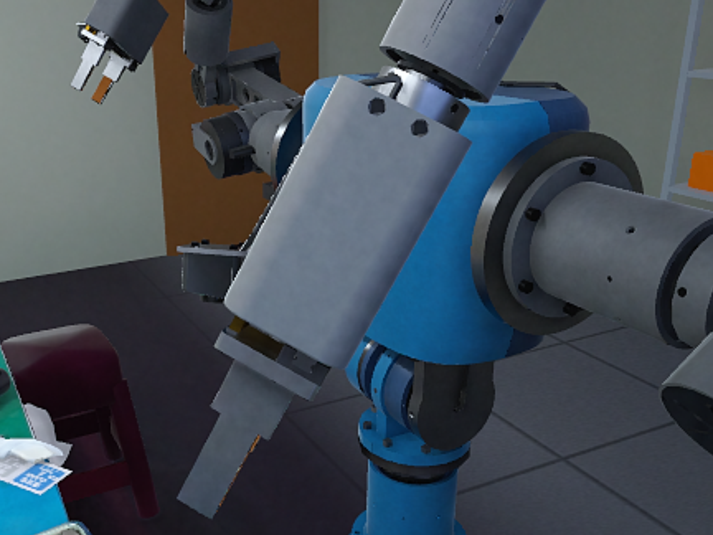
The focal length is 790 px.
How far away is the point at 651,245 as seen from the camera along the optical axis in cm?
54.8

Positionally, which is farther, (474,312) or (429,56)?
(474,312)

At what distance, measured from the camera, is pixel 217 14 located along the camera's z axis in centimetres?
115.9

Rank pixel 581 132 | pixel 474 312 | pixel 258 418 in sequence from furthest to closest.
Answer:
pixel 474 312 > pixel 581 132 > pixel 258 418

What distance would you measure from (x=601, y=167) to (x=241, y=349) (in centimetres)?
45.8

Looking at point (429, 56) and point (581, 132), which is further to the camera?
point (581, 132)

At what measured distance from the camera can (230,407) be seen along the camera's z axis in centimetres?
28.1

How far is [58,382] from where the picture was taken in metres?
1.810

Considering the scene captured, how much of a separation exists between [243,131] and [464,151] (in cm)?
84.7

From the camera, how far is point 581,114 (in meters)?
0.683

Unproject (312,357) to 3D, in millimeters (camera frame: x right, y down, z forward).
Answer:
(-14, 29, 253)

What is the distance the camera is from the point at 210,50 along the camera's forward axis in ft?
3.945

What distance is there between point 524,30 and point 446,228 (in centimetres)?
38.0

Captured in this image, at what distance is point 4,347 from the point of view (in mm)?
1922

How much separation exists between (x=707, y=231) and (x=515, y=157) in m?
0.143

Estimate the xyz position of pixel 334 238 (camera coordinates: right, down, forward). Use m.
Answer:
(-0.007, -0.009, 0.249)

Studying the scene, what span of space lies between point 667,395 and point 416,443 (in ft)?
1.320

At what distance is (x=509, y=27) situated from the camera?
29.0 centimetres

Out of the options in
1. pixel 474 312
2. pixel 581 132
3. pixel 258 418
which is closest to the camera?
pixel 258 418

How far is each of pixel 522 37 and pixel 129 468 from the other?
6.159ft

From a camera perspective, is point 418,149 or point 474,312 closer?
point 418,149

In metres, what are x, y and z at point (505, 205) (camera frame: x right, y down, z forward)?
(0.110, -0.046, 0.616)

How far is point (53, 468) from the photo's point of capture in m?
0.764
